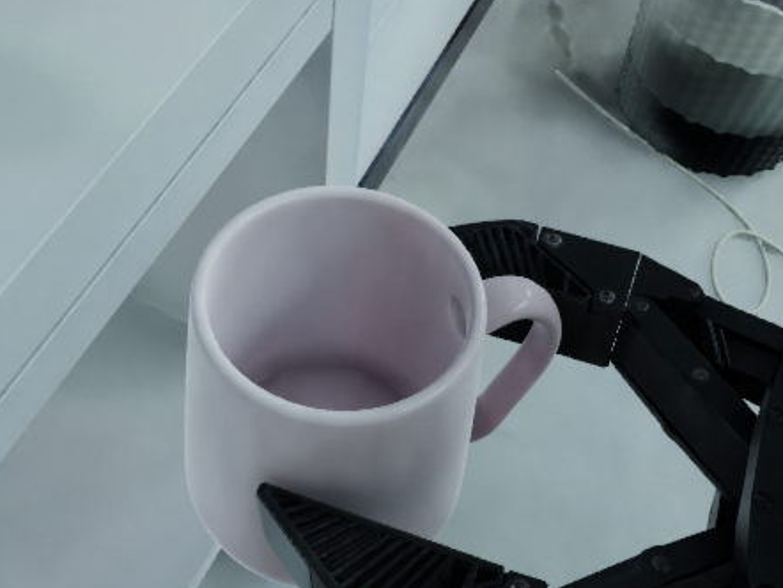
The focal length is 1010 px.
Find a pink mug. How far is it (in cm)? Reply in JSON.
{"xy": [360, 328], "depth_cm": 32.2}
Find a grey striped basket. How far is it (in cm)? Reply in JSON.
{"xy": [746, 9], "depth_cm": 162.1}
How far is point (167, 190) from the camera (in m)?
0.257
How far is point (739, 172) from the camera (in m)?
1.964
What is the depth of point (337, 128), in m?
0.367
